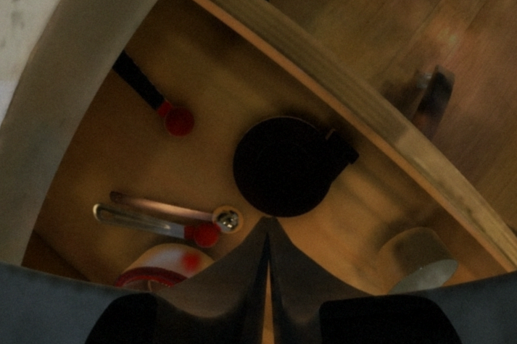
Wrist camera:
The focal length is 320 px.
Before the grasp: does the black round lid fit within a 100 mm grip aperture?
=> yes
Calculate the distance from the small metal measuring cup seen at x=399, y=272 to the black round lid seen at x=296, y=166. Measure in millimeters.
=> distance from the small metal measuring cup seen at x=399, y=272 to the black round lid seen at x=296, y=166 is roughly 93 mm
